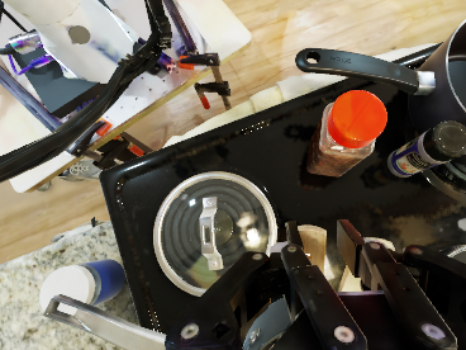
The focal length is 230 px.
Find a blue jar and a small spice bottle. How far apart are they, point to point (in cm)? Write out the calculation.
Blue jar: at (100, 269), depth ~ 34.8 cm
Small spice bottle: at (404, 162), depth ~ 33.1 cm
Difference in the image plane ~ 46.8 cm
Depth difference = 34.8 - 33.1 = 1.7 cm
Straight-line distance = sqrt(difference in the image plane**2 + depth difference**2) = sqrt(46.8**2 + 1.7**2) = 46.8 cm
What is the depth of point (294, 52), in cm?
144.9
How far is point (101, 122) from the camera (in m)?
0.547
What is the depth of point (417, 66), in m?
0.408
